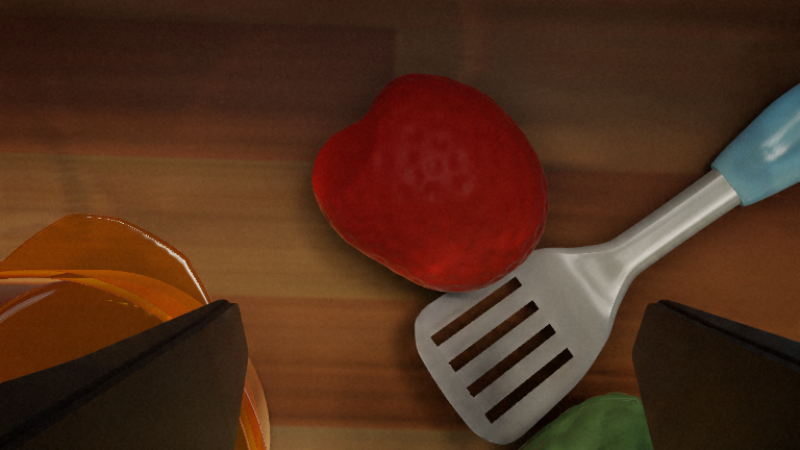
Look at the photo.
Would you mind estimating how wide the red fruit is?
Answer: I'd say 0.040m.
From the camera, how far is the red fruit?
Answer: That's 0.148m.
